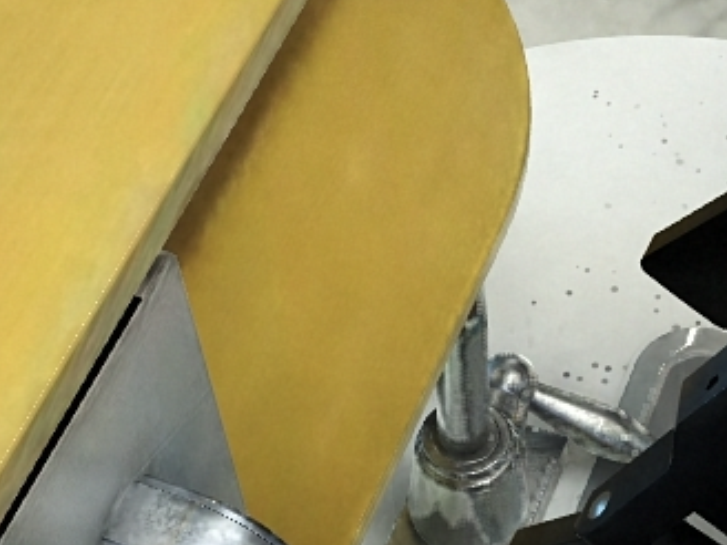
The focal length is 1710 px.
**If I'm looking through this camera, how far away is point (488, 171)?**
I'd estimate 47.7 centimetres.

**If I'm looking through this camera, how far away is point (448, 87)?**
I'd estimate 49.6 centimetres.

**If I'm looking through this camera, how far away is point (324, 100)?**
I'd estimate 49.7 centimetres.

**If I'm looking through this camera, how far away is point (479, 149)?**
I'd estimate 48.2 centimetres.

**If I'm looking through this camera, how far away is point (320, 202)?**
I'd estimate 47.5 centimetres.

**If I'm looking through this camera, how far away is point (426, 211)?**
I'd estimate 47.1 centimetres.

